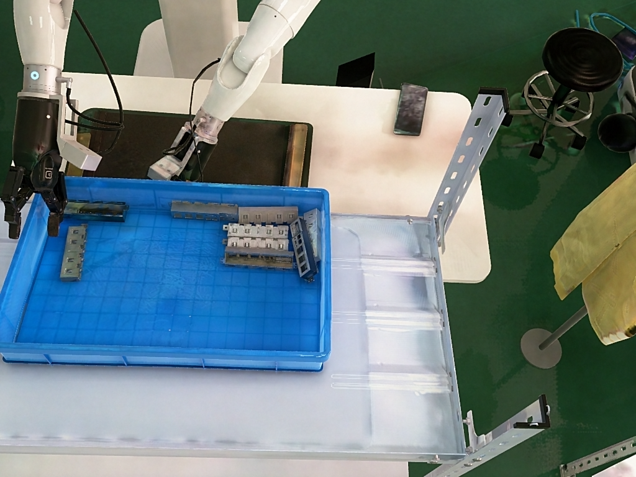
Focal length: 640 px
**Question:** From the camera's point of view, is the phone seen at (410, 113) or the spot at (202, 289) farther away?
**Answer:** The phone seen at (410, 113).

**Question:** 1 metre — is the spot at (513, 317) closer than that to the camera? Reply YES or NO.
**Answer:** NO.

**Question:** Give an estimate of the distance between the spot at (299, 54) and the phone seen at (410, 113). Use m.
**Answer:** 1.11 metres.

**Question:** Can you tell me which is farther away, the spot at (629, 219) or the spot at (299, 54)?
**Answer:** The spot at (299, 54).

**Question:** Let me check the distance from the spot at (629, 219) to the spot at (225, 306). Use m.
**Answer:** 0.93 metres.

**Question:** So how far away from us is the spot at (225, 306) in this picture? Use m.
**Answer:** 1.12 metres.

